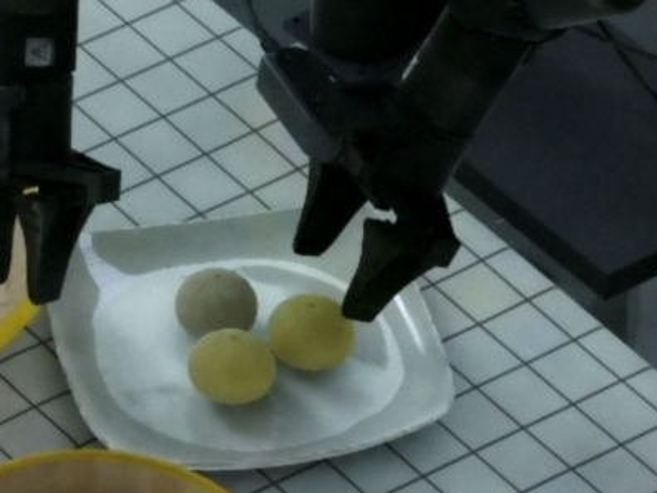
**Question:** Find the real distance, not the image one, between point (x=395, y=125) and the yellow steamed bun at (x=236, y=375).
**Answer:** 0.19 m

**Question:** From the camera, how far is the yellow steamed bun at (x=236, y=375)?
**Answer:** 3.93 m

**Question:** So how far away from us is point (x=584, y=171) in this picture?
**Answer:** 4.14 m

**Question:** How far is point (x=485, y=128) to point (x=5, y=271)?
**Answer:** 0.41 m

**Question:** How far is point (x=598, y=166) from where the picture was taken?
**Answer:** 4.15 m

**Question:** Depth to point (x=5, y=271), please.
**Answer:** 3.92 m

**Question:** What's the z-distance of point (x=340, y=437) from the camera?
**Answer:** 3.94 m

